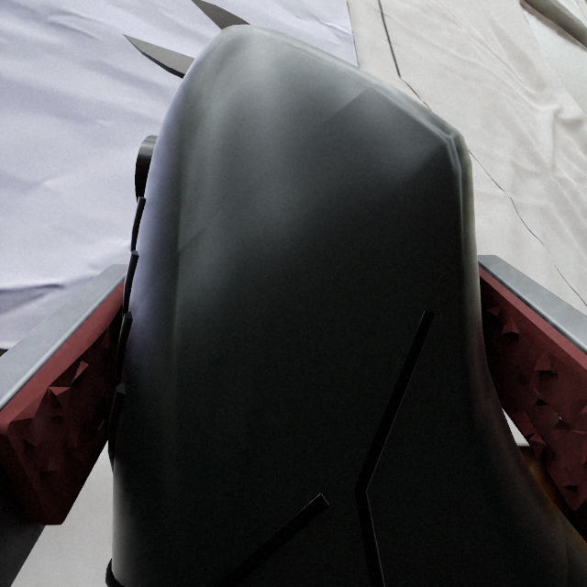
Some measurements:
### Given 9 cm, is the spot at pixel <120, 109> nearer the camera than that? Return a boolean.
false

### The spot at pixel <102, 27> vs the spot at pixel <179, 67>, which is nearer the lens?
spot at pixel <179, 67>

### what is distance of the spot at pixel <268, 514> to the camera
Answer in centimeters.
3.4

